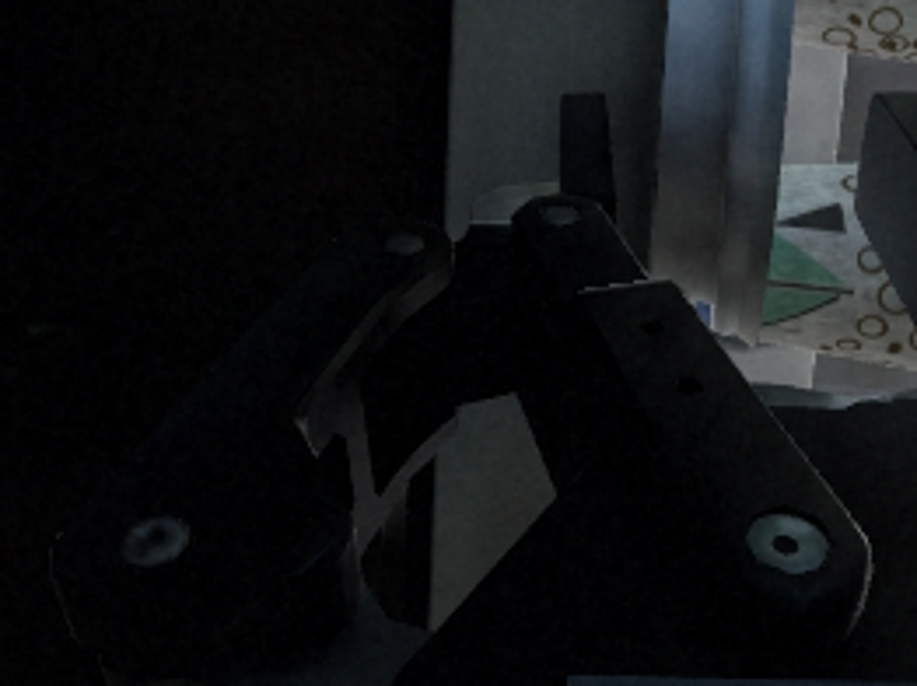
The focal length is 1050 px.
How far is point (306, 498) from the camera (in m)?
0.085
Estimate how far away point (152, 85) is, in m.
0.201
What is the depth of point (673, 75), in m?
0.161
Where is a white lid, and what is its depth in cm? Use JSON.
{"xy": [712, 89], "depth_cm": 16.0}
